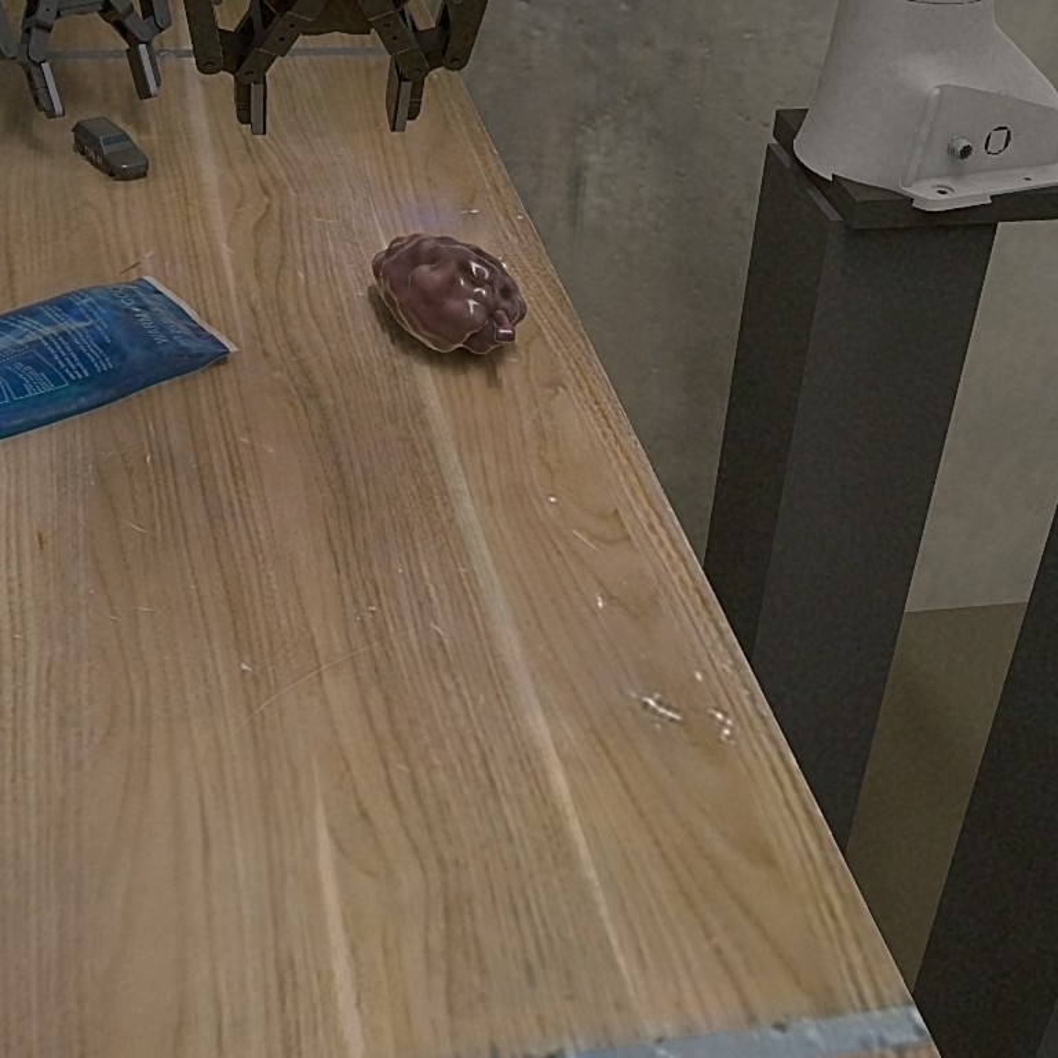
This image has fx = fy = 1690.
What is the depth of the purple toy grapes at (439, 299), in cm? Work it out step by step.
Real span ≈ 7.2 cm
Opposite edges: (403, 327), (496, 257)
Apparent span = √((496 - 403)² + (327 - 257)²) = 116 px
Distance from the camera = focal length · real span / apparent span = 1690 · 7.2 / 116 = 104.9 cm
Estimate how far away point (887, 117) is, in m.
1.234
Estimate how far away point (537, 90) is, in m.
1.750
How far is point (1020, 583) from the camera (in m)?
2.320
